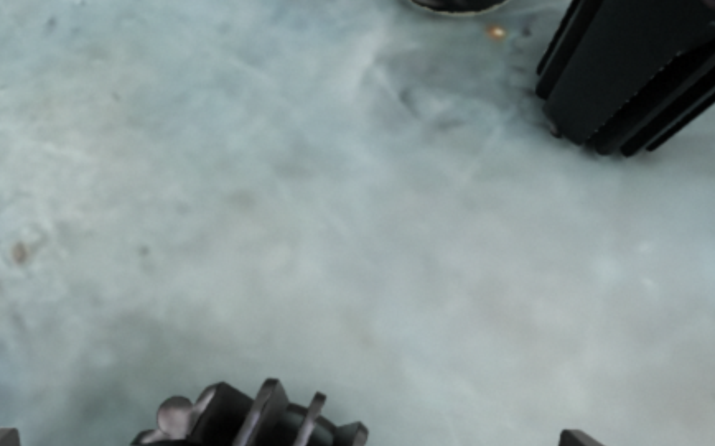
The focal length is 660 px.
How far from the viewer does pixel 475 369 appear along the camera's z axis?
175 mm

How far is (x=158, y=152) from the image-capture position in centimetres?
18.7

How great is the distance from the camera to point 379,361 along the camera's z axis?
174 mm

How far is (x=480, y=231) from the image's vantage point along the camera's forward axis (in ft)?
0.618

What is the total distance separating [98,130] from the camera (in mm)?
187

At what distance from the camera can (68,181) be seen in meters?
0.181

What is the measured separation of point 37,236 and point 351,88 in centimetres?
10.1

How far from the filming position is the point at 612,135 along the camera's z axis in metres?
0.189

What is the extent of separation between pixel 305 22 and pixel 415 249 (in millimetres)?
82

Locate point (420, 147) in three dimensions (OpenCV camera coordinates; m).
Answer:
(0.018, -0.023, 0.196)

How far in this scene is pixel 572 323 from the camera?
0.182m

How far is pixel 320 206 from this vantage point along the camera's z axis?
18.6 centimetres

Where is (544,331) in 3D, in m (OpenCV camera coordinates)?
(0.048, 0.028, 0.181)

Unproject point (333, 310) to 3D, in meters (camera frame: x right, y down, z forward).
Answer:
(-0.007, 0.023, 0.177)

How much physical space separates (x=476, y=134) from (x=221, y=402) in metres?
0.123

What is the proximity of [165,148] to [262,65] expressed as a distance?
41 millimetres

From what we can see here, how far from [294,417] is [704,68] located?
118mm

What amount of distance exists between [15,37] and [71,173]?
0.177 ft
